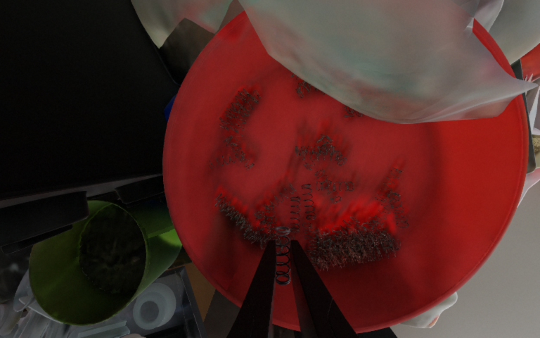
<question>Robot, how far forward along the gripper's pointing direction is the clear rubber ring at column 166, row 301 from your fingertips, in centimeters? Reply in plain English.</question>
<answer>Counting only the direction the gripper points, the clear rubber ring at column 166, row 301 is ahead of the jaw tips by 3.4 centimeters.</answer>
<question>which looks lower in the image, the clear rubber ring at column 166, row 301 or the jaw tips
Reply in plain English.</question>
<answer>In the image, the clear rubber ring at column 166, row 301 appears lower than the jaw tips.</answer>
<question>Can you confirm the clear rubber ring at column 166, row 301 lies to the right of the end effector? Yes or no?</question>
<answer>no</answer>
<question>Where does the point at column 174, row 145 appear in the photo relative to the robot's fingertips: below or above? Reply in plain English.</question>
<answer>In the photo, the point at column 174, row 145 is above the robot's fingertips.</answer>
